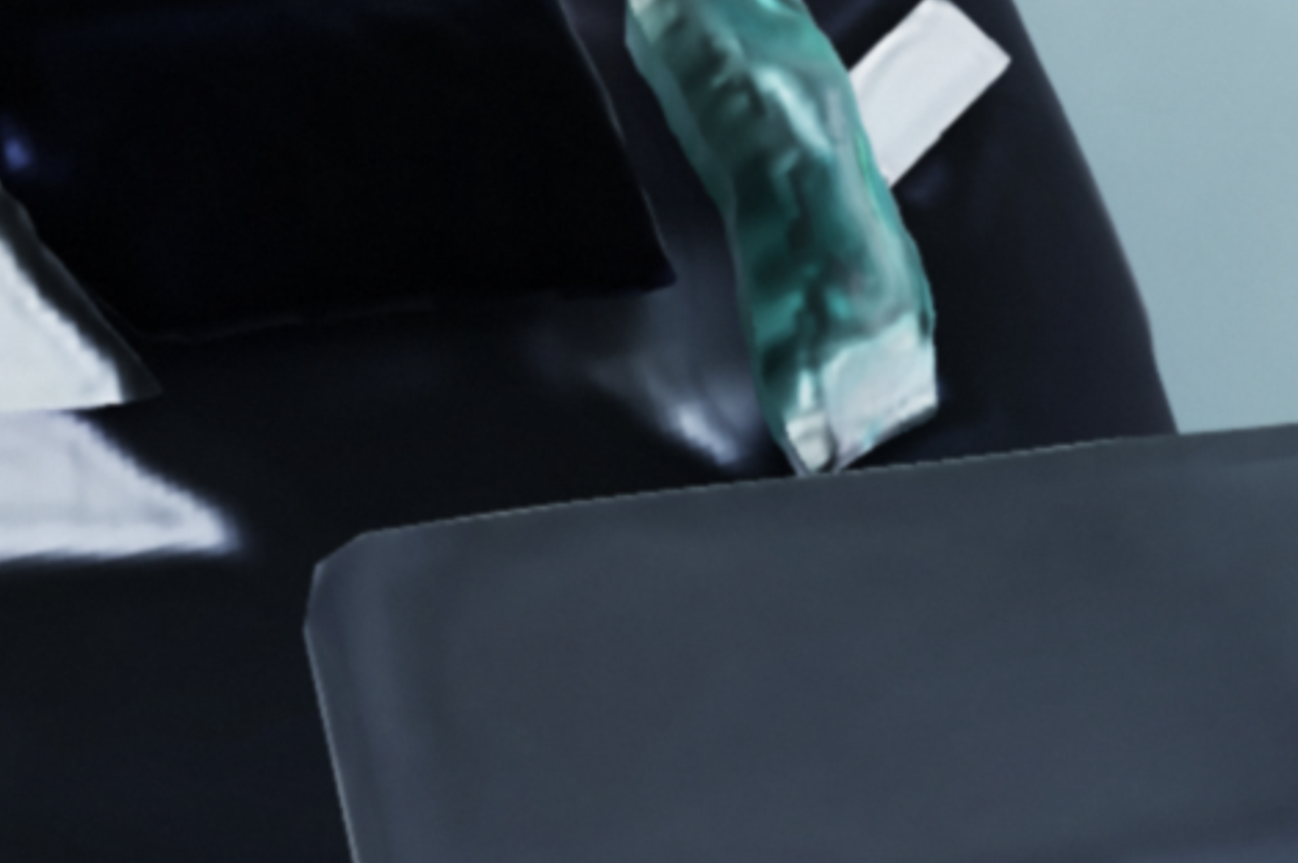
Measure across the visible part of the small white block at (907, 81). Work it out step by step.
Actual span: about 4.0 cm
Edges: (874, 49), (951, 124)
Span in pixels = sqrt((951 - 874)^2 + (124 - 49)^2) = 107 px
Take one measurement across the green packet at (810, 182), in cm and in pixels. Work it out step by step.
Actual span: about 5.4 cm
Edges: (722, 215), (876, 159)
Span in pixels = sqrt((876 - 722)^2 + (215 - 159)^2) = 164 px
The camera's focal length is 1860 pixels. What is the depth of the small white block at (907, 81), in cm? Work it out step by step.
Depth = focal length * actual span / span in pixels = 1860 * 4.0 / 107 = 69.5 cm
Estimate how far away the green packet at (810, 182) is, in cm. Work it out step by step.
Depth = focal length * actual span / span in pixels = 1860 * 5.4 / 164 = 61.2 cm
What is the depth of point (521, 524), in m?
0.28
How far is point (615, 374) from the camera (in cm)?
60.2
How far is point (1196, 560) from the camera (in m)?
0.28
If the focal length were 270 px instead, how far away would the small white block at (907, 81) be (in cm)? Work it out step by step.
Depth = focal length * actual span / span in pixels = 270 * 4.0 / 107 = 10.1 cm
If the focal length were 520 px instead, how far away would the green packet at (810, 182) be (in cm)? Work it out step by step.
Depth = focal length * actual span / span in pixels = 520 * 5.4 / 164 = 17.1 cm
